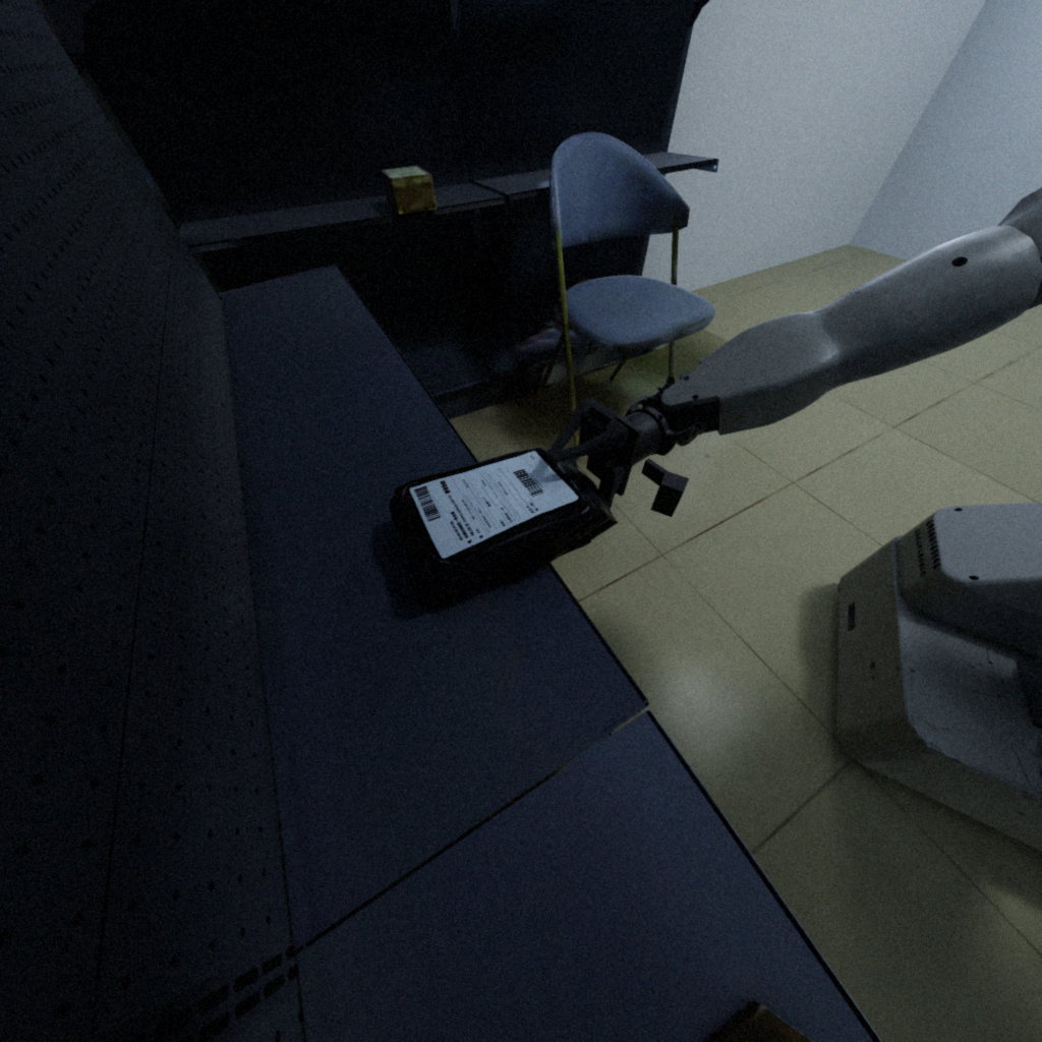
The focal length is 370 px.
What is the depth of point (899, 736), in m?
0.657
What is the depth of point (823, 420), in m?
1.507
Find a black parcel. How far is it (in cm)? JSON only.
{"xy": [524, 494], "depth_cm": 38.4}
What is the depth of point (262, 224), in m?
1.024
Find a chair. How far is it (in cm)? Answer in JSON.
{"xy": [637, 205], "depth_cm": 117.6}
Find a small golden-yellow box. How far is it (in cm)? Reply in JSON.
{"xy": [419, 184], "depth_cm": 100.6}
